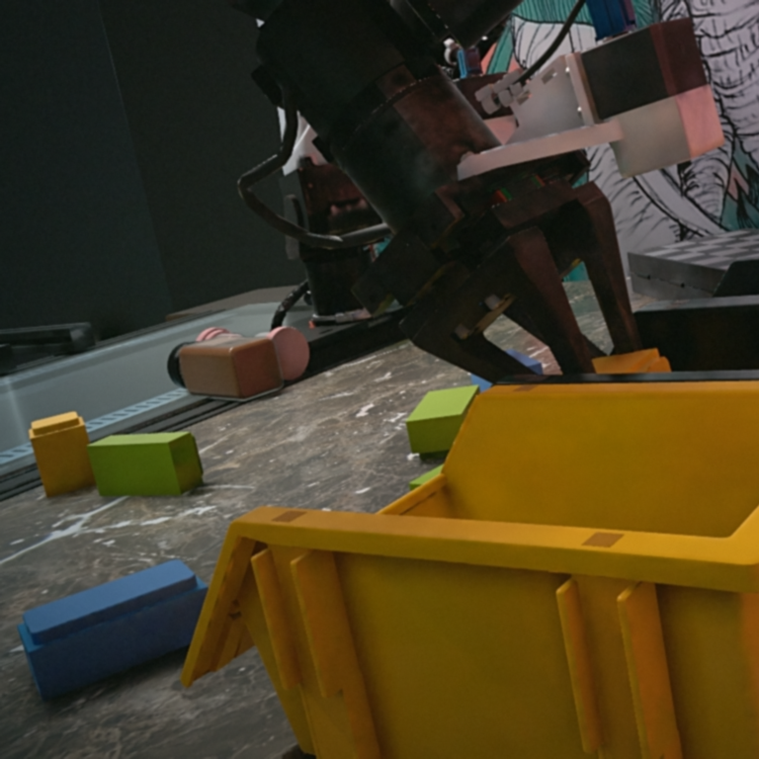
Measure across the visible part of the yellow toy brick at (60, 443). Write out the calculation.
Real size ~ 4.8 cm
Edge pixels: (53, 417), (73, 491)
Size in the image = sqrt((73 - 53)**2 + (491 - 417)**2) = 77 px
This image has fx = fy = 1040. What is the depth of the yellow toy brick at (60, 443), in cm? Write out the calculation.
Distance = focal length * real size / size in the image = 1040 * 4.8 / 77 = 64.8 cm
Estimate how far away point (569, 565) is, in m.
0.207
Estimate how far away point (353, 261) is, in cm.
93.2
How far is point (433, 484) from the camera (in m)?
0.359
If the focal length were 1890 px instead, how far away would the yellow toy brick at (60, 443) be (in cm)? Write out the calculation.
Distance = focal length * real size / size in the image = 1890 * 4.8 / 77 = 117.8 cm
